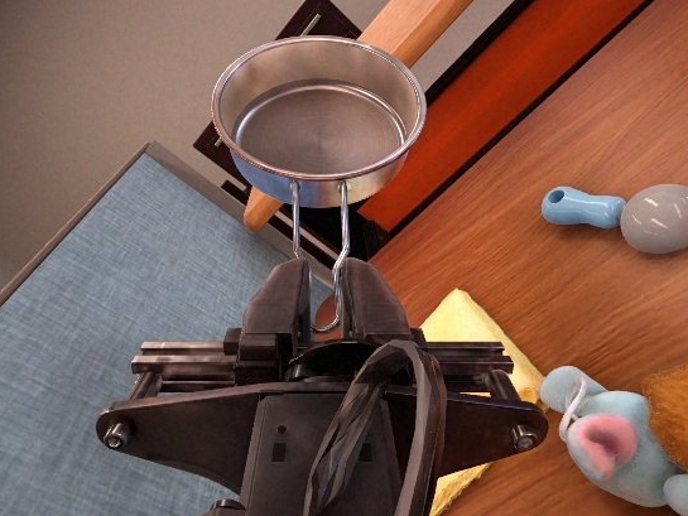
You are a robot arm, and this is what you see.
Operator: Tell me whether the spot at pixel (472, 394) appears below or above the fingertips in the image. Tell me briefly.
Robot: In the image, the spot at pixel (472, 394) is below the fingertips.
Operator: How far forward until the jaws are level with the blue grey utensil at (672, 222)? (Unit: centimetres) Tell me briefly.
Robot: About 4.7 centimeters along the axis.
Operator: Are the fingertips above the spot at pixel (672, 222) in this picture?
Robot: No.
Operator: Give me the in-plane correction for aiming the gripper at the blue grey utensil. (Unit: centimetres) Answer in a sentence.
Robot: That's 15.5 centimeters to the right and 0.8 centimeters up.
